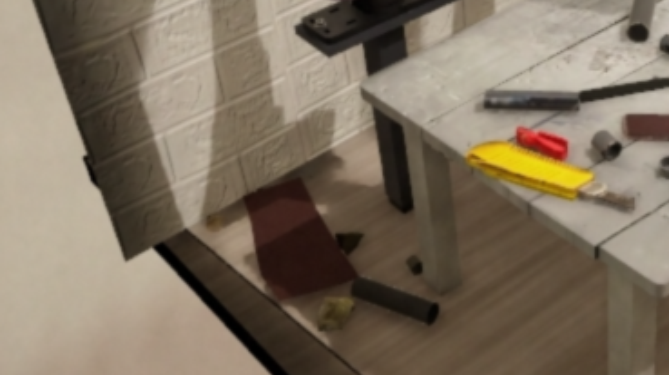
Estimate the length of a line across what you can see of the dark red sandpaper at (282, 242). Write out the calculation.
Actual size ≈ 10.9 cm
Edge pixels: (255, 252), (328, 227)
Size in pixels = √((328 - 255)² + (252 - 227)²) = 77 px
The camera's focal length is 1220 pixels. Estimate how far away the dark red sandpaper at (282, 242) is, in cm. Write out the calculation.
Distance = focal length × actual size / size in pixels = 1220 × 10.9 / 77 = 172.7 cm
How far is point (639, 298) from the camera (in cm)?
128.9
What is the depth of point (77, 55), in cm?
153.1
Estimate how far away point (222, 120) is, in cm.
173.6
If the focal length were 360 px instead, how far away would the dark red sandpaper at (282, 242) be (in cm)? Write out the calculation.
Distance = focal length × actual size / size in pixels = 360 × 10.9 / 77 = 51.0 cm
